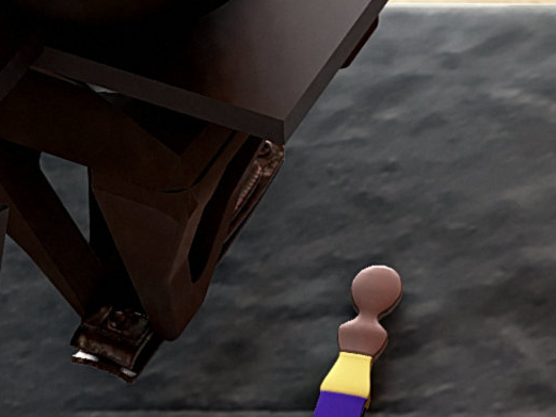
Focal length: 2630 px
### From where the camera stands, is point (66, 129) or point (197, 363) closer?
Point (66, 129)

### What is the depth value of point (69, 19) (mm)?
471 millimeters

### What's the spatial distance between point (197, 363) and point (69, 19) (mm)?
121 millimeters

### Report the depth value at point (508, 77). Give it in mm.
639 millimeters

